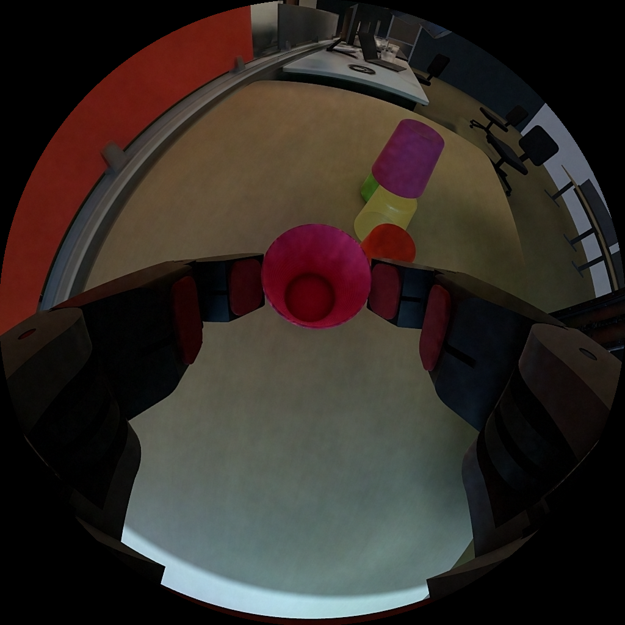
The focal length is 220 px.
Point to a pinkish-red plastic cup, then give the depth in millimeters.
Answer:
[339, 281], 203 millimeters

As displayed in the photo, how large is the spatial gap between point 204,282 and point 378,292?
11.1 centimetres

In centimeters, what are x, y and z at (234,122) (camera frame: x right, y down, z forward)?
(-19.0, -46.4, 35.9)

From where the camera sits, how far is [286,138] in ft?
1.14

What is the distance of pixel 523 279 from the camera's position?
12.85 inches

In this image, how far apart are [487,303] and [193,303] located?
10.9 centimetres

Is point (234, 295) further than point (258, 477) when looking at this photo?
No

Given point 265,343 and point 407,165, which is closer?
point 407,165

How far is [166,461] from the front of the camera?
0.674 feet

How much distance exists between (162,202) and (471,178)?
0.72 meters

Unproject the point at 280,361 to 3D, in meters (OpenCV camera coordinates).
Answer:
(-0.038, 0.058, 0.253)

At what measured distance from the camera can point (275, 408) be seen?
0.24 meters

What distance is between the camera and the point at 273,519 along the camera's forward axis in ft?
0.66

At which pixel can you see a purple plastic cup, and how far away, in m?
[409, 176], 0.192 m

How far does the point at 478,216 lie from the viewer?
0.35 meters

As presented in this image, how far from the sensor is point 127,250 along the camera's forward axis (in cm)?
26.8

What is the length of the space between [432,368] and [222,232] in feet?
1.02

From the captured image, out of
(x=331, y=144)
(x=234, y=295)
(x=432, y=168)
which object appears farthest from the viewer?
(x=331, y=144)

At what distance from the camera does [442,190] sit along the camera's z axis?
13.77 inches
